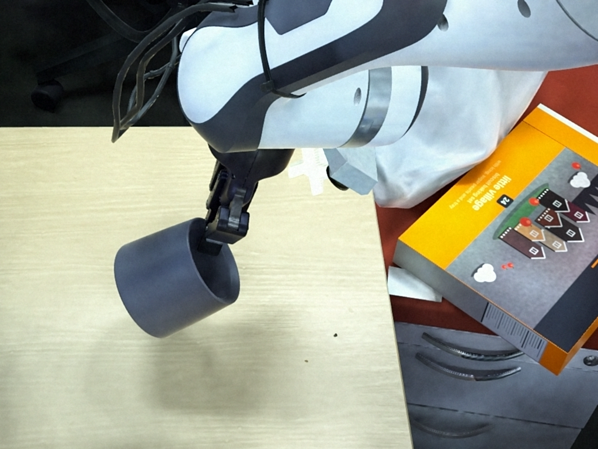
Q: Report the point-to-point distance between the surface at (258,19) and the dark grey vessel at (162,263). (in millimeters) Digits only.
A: 338
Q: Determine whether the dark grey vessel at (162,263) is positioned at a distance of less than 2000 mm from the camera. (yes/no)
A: Yes
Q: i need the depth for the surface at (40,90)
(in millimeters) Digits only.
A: 2190
